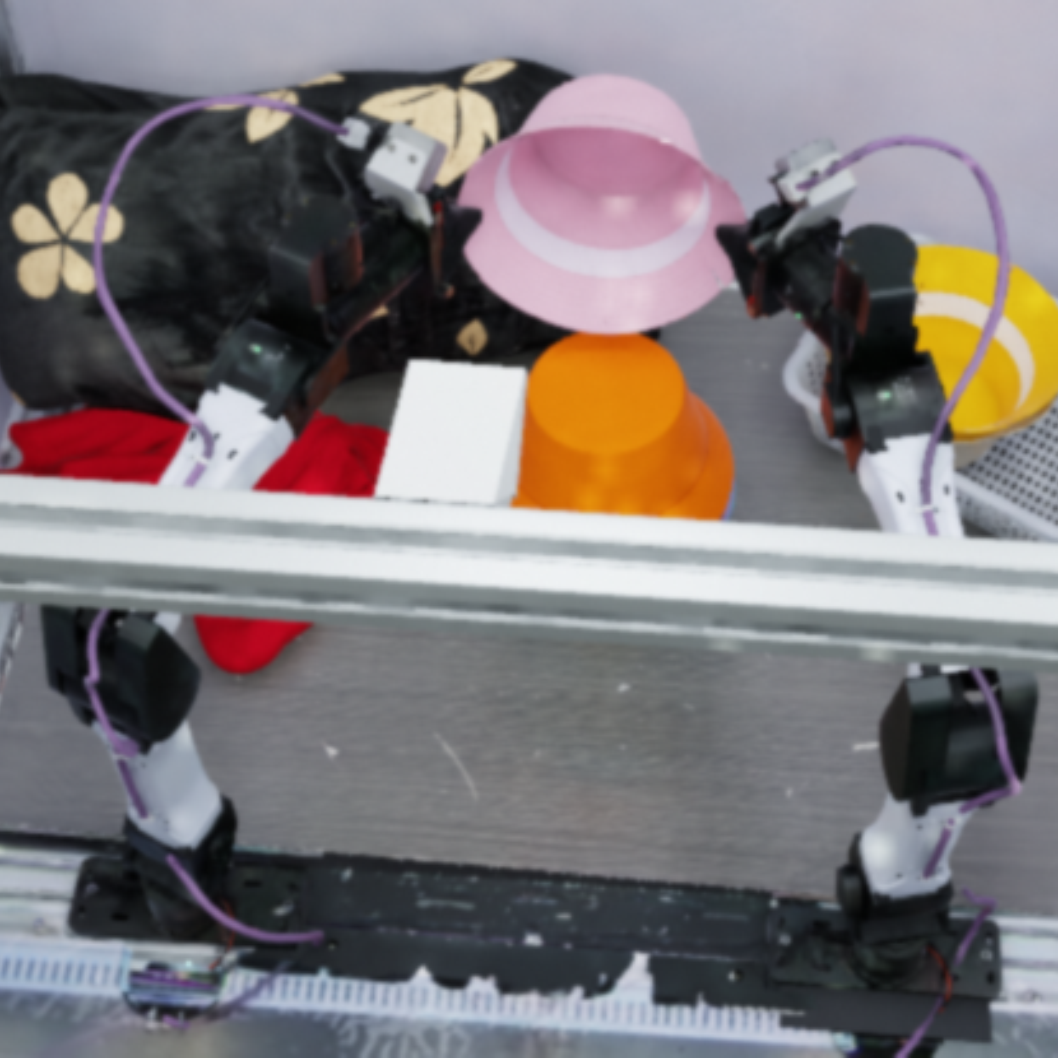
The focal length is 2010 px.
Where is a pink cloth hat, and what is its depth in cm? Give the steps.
Location: (564, 248)
Opposite edges: (529, 117), (666, 323)
Apparent size = sqrt((666 - 529)**2 + (323 - 117)**2) = 247 px
Real size ~ 21.9 cm
Depth = focal length * real size / apparent size = 2010 * 21.9 / 247 = 178.2 cm
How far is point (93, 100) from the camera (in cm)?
198.4
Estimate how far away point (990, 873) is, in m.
1.796
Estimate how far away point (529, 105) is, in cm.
194.0
